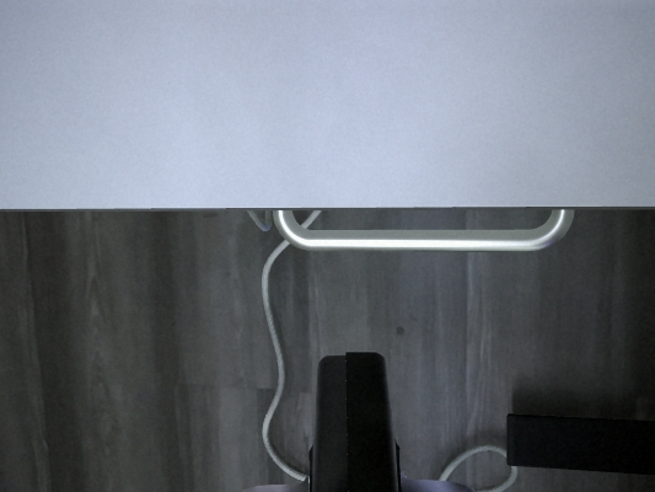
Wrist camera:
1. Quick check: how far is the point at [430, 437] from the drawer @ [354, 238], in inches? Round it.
34 inches.
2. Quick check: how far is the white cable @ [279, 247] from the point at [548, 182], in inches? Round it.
36 inches.
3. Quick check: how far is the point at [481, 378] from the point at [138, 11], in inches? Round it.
38 inches.
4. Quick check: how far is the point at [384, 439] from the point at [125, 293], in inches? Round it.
43 inches.
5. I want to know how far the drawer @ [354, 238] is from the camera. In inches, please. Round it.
10 inches.
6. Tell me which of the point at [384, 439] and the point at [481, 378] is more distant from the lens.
The point at [481, 378].
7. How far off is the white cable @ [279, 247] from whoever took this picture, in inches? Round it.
41 inches.
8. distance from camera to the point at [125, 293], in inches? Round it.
45 inches.
